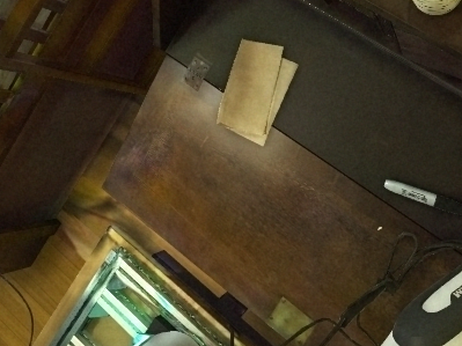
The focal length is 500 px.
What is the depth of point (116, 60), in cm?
175.7
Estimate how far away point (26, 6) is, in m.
1.204
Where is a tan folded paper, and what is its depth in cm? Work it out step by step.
Location: (263, 63)
Edge pixels: (235, 132), (273, 45)
Span in the image = sqrt((273 - 235)^2 + (132 - 45)^2) = 95 px
Real span ≈ 18.1 cm
Depth = focal length * real span / span in the image = 500 * 18.1 / 95 = 95.3 cm
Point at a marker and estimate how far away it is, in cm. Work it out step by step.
Location: (430, 198)
Edge pixels: (384, 183), (435, 200)
Span in the image = sqrt((435 - 384)^2 + (200 - 183)^2) = 54 px
Real span ≈ 8.7 cm
Depth = focal length * real span / span in the image = 500 * 8.7 / 54 = 80.6 cm
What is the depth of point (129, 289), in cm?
105.3
